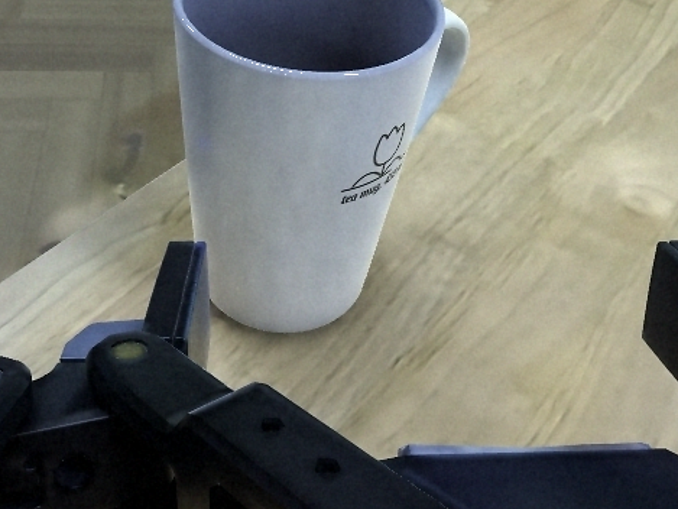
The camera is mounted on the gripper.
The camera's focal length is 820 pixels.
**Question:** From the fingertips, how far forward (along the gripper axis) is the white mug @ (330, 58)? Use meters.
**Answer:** 0.151 m

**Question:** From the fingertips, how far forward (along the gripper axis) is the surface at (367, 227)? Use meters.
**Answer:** 0.106 m

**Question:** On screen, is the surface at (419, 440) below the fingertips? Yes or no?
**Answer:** yes

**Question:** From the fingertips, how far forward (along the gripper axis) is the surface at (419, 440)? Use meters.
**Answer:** 0.084 m

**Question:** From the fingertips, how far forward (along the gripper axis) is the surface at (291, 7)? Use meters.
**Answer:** 0.147 m

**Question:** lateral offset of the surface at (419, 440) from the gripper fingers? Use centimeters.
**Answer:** 2.1 cm to the right

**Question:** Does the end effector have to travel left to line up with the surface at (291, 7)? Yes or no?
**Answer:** yes

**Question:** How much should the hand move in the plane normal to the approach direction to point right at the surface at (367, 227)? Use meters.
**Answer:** 0.003 m to the right, 0.038 m down

